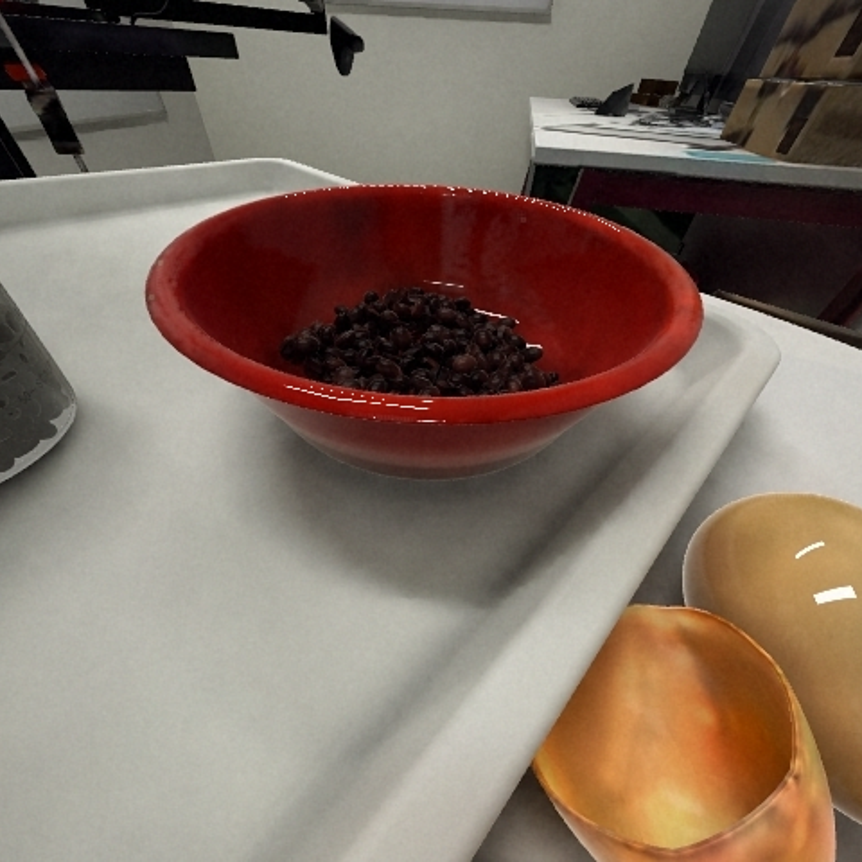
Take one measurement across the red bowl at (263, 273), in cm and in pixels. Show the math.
True size ≈ 12.1 cm
Opposite edges: (152, 322), (694, 342)
Size in the image = √((694 - 152)² + (342 - 322)²) = 542 px
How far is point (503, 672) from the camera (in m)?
0.062
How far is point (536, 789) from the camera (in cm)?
7.5
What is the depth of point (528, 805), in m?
0.073
